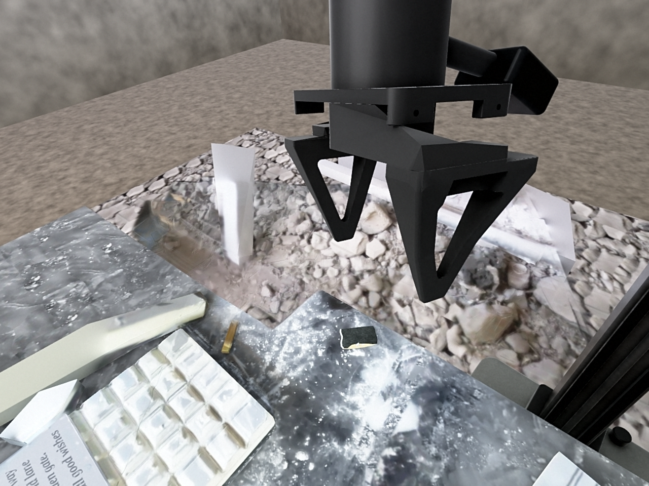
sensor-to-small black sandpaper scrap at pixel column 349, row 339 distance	43 centimeters
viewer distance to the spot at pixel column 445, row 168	13 centimeters
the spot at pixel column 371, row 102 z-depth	15 centimeters
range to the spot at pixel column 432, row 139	13 centimeters
